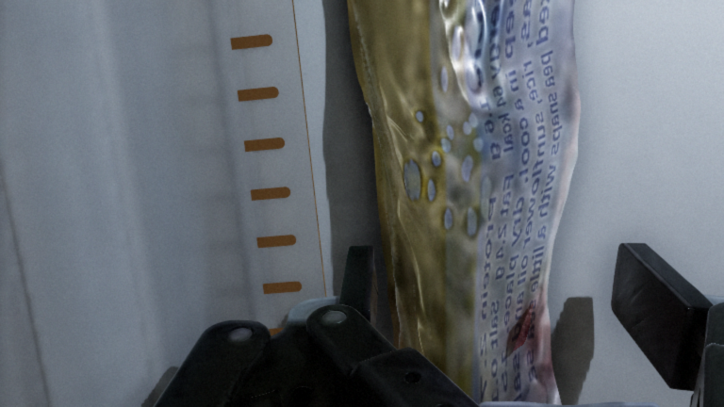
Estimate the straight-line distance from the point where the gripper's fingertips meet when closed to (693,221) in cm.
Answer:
6.4

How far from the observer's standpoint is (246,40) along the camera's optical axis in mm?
169

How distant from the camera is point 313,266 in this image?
181mm

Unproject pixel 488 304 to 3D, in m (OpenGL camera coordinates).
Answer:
(0.034, -0.027, -0.153)

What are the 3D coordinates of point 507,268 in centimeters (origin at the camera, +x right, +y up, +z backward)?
(4.0, -1.8, -15.3)

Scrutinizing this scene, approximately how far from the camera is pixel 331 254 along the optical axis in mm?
180

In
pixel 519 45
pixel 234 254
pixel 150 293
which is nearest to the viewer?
pixel 150 293

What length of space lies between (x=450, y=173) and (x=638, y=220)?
2.67 inches

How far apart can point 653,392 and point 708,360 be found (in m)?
0.101

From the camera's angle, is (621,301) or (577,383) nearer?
(621,301)

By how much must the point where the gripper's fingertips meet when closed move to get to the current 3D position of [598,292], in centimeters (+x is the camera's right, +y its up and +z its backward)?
(3.6, -0.9, -0.9)

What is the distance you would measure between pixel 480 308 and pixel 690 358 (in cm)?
4.9

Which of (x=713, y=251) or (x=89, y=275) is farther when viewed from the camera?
(x=713, y=251)

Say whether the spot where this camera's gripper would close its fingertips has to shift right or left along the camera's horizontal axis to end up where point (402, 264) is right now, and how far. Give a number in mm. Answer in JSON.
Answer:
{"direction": "left", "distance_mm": 27}

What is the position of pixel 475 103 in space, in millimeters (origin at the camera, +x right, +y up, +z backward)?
(29, 26, -145)

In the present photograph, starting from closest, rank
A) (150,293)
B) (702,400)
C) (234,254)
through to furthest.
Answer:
(702,400) → (150,293) → (234,254)

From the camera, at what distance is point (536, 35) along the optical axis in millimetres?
149

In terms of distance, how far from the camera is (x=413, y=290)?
154mm

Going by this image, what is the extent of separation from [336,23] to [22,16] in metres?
0.091

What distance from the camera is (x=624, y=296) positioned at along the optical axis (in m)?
0.152

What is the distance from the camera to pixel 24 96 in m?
0.096

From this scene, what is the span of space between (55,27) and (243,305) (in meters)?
0.099

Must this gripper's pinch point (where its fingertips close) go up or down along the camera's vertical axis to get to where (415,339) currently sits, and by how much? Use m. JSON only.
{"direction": "down", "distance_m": 0.018}

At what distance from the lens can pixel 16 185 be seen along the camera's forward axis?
95mm

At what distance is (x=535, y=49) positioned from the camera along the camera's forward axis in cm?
14.9

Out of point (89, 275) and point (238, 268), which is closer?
point (89, 275)

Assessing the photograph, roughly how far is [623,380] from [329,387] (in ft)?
0.374
